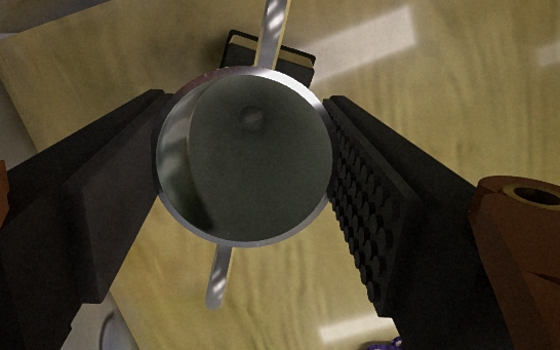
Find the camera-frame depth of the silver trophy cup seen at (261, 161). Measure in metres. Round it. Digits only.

0.12

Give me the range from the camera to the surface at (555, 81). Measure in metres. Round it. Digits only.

0.23

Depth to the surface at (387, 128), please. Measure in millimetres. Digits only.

77

